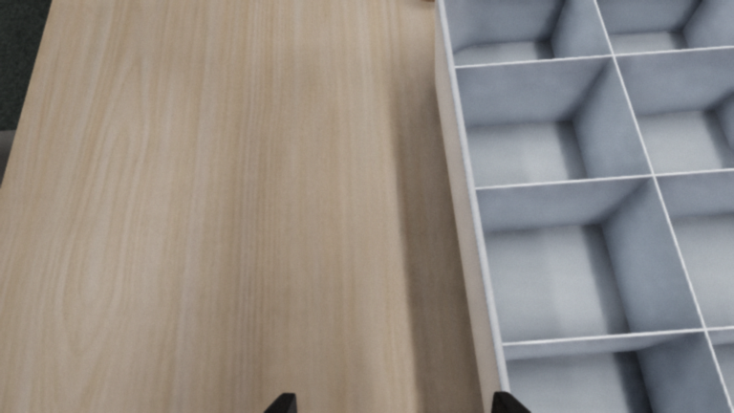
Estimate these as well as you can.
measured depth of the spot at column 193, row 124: 28.8 cm
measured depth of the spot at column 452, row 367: 23.0 cm
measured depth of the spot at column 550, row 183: 20.0 cm
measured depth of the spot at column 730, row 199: 22.9 cm
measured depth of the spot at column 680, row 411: 19.3 cm
